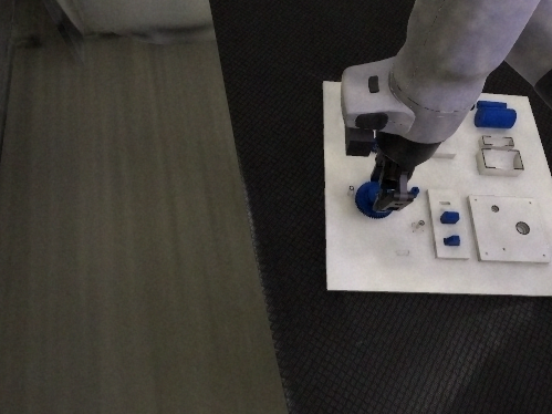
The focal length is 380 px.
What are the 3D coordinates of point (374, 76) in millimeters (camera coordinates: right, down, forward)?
(99, -127, 385)

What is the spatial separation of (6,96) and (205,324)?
121.3cm

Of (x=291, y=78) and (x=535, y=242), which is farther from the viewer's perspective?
(x=291, y=78)

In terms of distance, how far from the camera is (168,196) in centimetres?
145.2

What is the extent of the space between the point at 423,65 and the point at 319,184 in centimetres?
29.3

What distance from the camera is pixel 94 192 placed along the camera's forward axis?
1.457 metres

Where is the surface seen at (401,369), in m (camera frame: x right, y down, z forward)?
(0.164, 0.211, 0.464)

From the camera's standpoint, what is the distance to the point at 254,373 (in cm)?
114.8

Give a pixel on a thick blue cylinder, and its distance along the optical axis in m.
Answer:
(485, 116), 0.627 m

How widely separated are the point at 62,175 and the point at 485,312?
58.11 inches

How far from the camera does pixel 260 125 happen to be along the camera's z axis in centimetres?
65.4

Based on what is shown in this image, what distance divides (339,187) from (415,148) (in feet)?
0.639

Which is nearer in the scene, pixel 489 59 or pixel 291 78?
pixel 489 59

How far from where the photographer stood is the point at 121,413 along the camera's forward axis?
1.096 metres

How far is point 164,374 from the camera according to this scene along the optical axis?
1.148 metres

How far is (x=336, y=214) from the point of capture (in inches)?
22.32

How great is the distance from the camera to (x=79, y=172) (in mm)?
1497

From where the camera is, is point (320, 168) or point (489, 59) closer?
point (489, 59)
